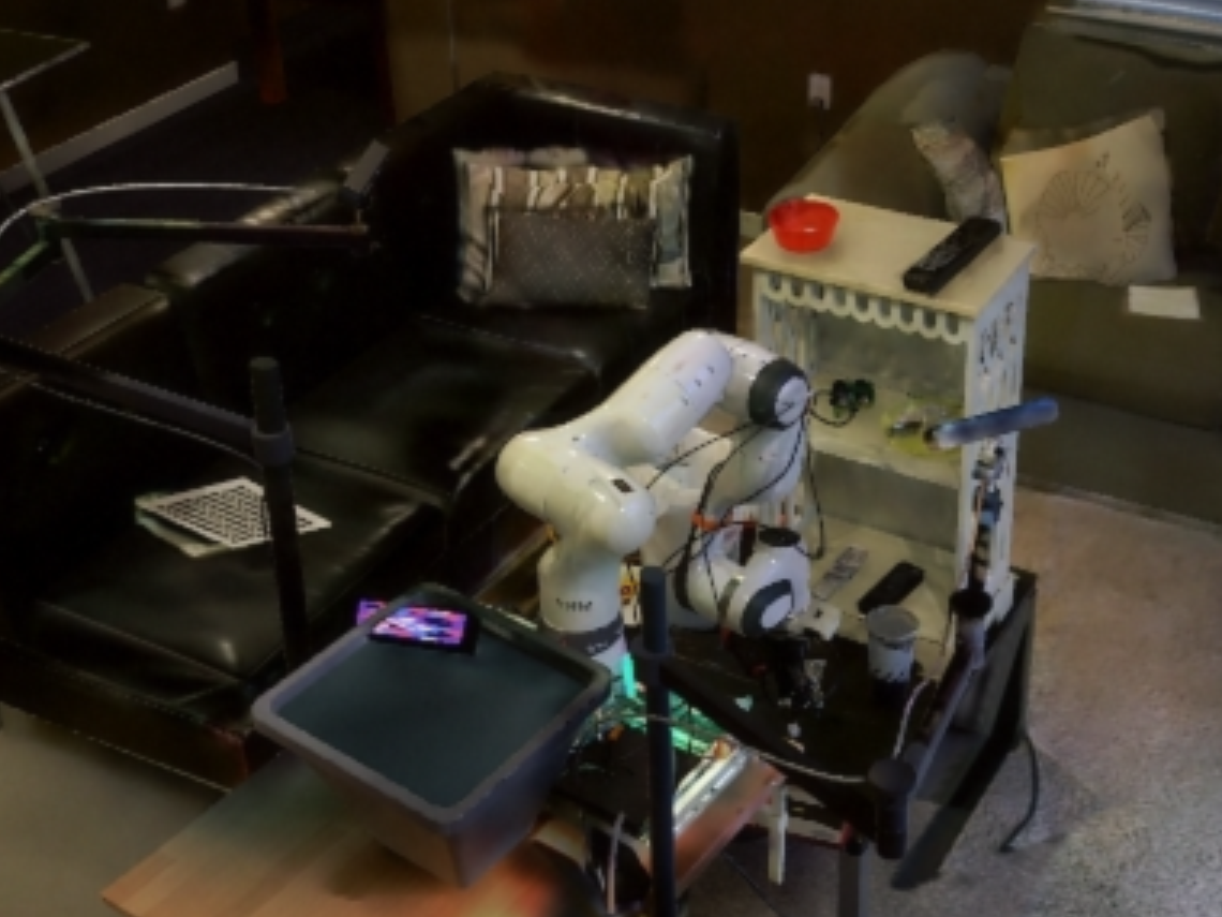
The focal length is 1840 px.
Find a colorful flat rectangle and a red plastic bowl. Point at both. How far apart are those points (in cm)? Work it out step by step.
Colorful flat rectangle: pixel (416, 625), depth ≈ 241.4 cm
Red plastic bowl: pixel (805, 210), depth ≈ 303.7 cm
Difference in the image plane ≈ 80.3 cm
Depth difference = 303.7 - 241.4 = 62.3 cm
Distance = sqrt(difference in the image plane^2 + depth difference^2) = sqrt(80.3^2 + 62.3^2) = 101.6 cm
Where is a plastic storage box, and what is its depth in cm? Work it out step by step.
Location: (477, 783)
Opposite edges: (321, 652), (549, 788)
Span in the image = sqrt((549 - 321)^2 + (788 - 652)^2) = 265 px
True span ≈ 34.0 cm
Distance = focal length * true span / span in the image = 1840 * 34.0 / 265 = 236.1 cm
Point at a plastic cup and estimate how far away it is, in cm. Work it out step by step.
Location: (892, 674)
Opposite edges: (892, 604), (892, 707)
Span in the image = 707 - 604 = 103 px
True span ≈ 17.4 cm
Distance = focal length * true span / span in the image = 1840 * 17.4 / 103 = 310.8 cm
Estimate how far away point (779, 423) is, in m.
2.576
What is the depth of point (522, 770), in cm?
218.9
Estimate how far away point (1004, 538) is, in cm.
326.4
